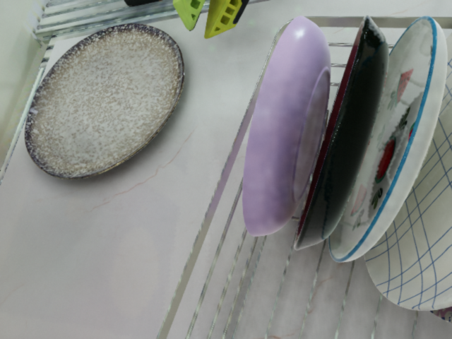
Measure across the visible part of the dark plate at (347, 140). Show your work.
True size ≈ 16.5 cm
Opposite edges: (315, 244), (379, 29)
Size in pixels = √((379 − 315)² + (244 − 29)²) = 224 px
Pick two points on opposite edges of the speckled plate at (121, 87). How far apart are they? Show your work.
True size ≈ 27.8 cm
Opposite edges: (38, 166), (169, 35)
Size in pixels = √((169 − 38)² + (166 − 35)²) = 185 px
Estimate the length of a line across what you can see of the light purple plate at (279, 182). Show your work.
True size ≈ 17.8 cm
Opposite edges: (260, 235), (312, 21)
Size in pixels = √((312 − 260)² + (235 − 21)²) = 220 px
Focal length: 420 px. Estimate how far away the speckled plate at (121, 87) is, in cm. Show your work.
Depth = focal length × true size ÷ size in pixels = 420 × 27.8 ÷ 185 = 63.1 cm
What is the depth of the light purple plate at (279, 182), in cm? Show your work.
Depth = focal length × true size ÷ size in pixels = 420 × 17.8 ÷ 220 = 34.0 cm
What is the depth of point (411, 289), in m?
0.295
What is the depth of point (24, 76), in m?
0.799
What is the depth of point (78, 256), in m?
0.537
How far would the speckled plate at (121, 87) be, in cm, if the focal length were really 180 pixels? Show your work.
Depth = focal length × true size ÷ size in pixels = 180 × 27.8 ÷ 185 = 27.0 cm
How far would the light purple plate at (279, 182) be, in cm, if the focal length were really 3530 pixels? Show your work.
Depth = focal length × true size ÷ size in pixels = 3530 × 17.8 ÷ 220 = 285.6 cm
